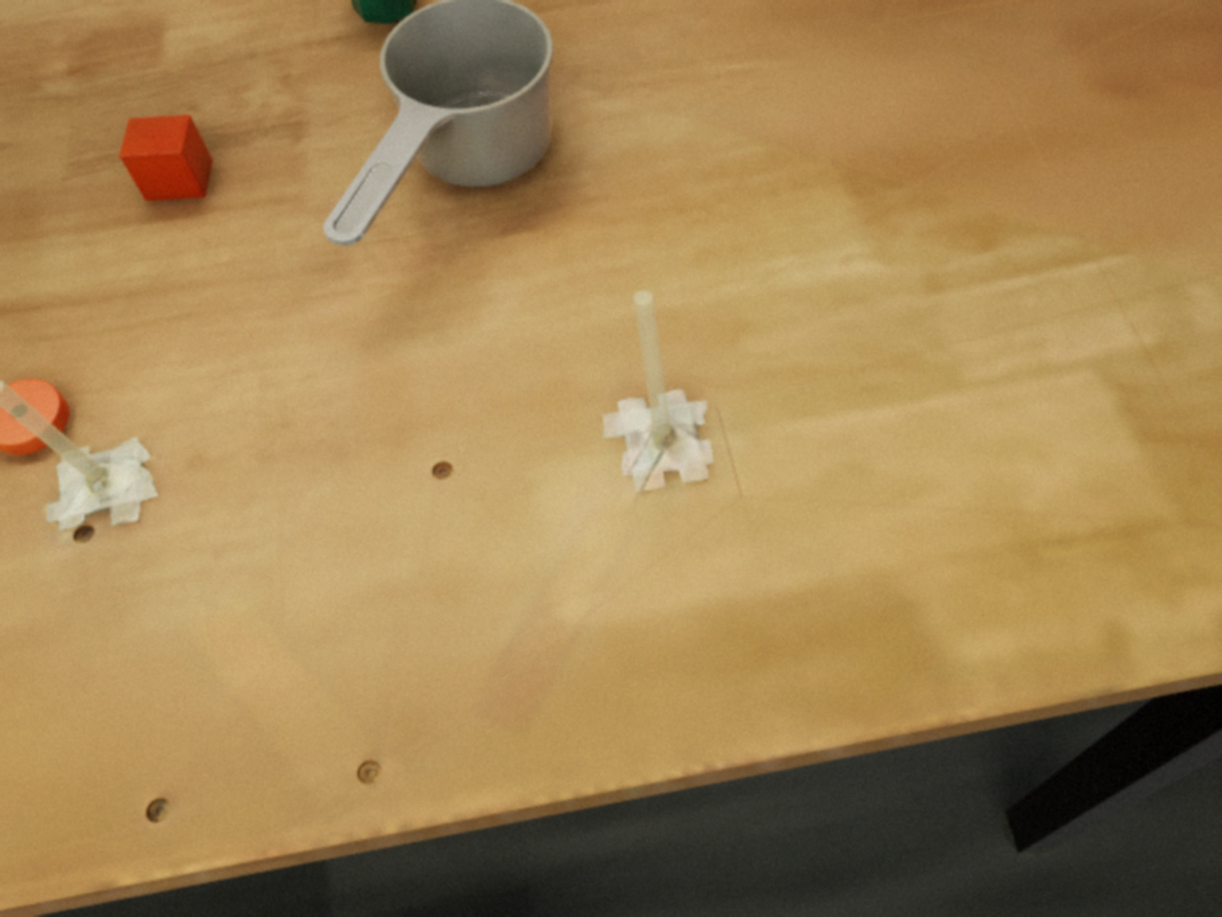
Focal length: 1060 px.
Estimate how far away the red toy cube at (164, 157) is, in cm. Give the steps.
Actual size ≈ 4.6 cm
Edges: (121, 160), (209, 155)
Apparent size = √((209 - 121)² + (160 - 155)²) = 88 px
Depth = focal length × actual size / apparent size = 1060 × 4.6 / 88 = 55.4 cm
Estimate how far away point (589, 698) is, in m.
0.421
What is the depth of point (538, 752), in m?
0.411
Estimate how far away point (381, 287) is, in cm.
53.1
